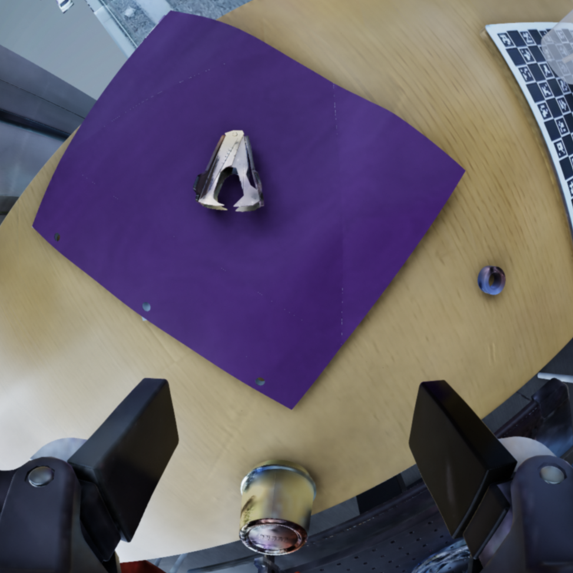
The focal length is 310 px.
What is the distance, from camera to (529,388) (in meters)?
1.049

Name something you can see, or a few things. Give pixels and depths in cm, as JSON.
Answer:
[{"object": "small ring", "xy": [486, 275], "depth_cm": 22.1}, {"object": "purple folder", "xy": [315, 169], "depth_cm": 21.1}, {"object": "staple remover", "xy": [204, 185], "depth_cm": 18.7}, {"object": "metal cup", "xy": [278, 528], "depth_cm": 19.7}]

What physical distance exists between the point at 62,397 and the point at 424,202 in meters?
0.387

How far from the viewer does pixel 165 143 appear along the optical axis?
0.673ft

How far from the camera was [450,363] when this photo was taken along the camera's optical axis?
0.810 feet

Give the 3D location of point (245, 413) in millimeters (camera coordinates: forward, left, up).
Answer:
(257, 36, -111)

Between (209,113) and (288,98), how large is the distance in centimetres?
6.0

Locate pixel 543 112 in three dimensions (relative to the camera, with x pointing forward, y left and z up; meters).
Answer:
(0.192, -0.244, 0.168)

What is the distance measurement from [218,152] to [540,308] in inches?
12.58

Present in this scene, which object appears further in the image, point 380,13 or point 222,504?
point 222,504

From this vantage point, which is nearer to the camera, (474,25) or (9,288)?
(474,25)

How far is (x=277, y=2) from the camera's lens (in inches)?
7.59

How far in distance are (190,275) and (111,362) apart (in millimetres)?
123

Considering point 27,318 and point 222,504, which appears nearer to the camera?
point 27,318

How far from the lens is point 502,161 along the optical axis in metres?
0.214

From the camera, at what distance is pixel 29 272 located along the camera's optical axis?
9.34 inches

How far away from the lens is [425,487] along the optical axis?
0.274 metres

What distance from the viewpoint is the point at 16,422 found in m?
0.272
